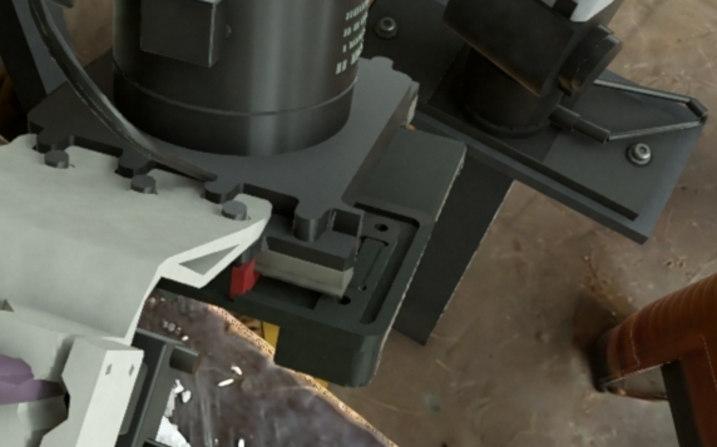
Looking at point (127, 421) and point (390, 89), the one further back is point (390, 89).
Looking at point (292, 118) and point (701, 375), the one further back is point (701, 375).
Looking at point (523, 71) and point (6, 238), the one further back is point (523, 71).
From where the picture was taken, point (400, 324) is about 103.7 cm away.
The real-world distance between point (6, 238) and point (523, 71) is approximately 40.1 cm.
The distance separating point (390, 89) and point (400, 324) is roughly 79.8 cm.
